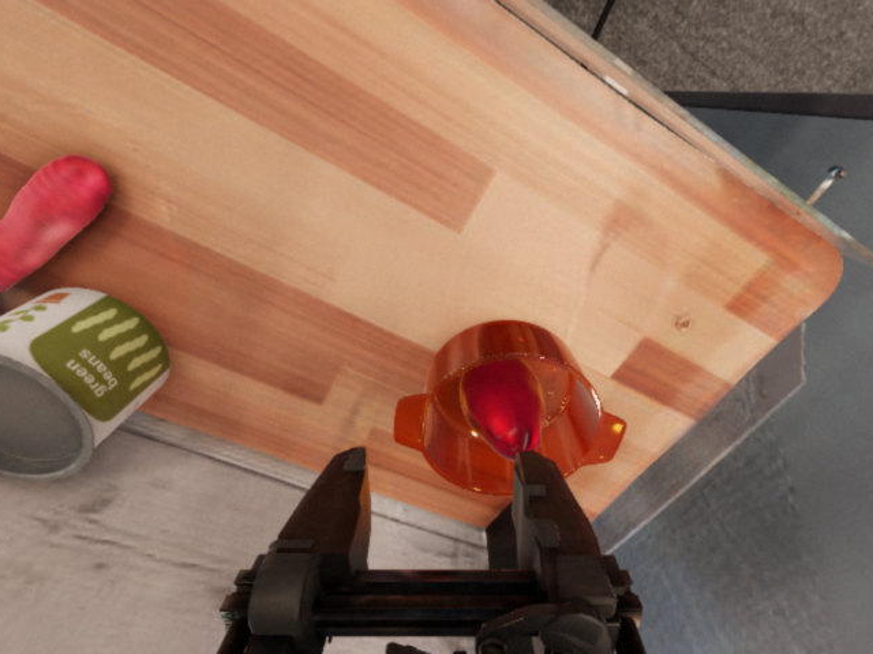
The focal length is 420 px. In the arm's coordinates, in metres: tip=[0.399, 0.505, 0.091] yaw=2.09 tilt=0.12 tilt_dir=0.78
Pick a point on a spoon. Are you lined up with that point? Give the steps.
Spoon: pixel (74, 185)
Spot straight below the gripper: (444, 353)
Error right in the image ~ -0.136 m
Error up in the image ~ 0.084 m
Image right, in the arm's axes = (cos(yaw), sin(yaw)) = (cos(2.09), sin(2.09)) = (-0.496, 0.868)
Image up, in the arm's axes = (-sin(yaw), cos(yaw)) = (-0.868, -0.496)
Move = error right * image right + error up * image up = -0.136 * (-0.496, 0.868) + 0.084 * (-0.868, -0.496) = (-0.005, -0.160) m
Target = tip + move = (0.399, 0.505) + (-0.005, -0.160) = (0.394, 0.345) m
Distance to move = sqrt((-0.005)**2 + (-0.160)**2) = 0.160 m
Lined up (within 0.02 m)? 0.160 >= 0.02, so no
